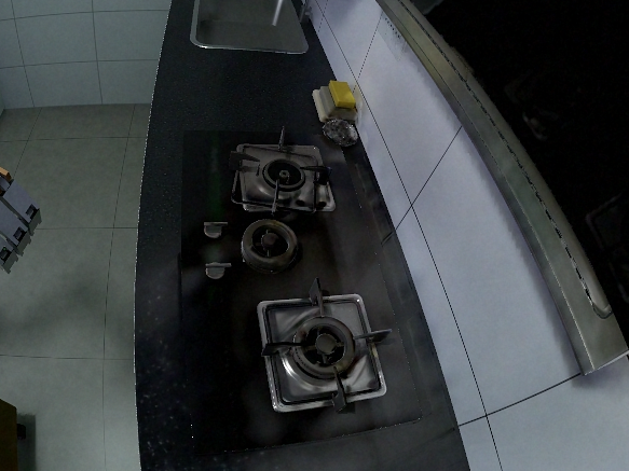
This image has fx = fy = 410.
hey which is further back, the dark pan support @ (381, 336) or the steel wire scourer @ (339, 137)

the steel wire scourer

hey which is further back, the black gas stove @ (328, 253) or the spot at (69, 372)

the spot at (69, 372)

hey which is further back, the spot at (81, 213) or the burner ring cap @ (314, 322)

the spot at (81, 213)

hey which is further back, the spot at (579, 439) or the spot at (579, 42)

the spot at (579, 439)

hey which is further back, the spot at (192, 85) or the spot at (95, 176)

the spot at (95, 176)

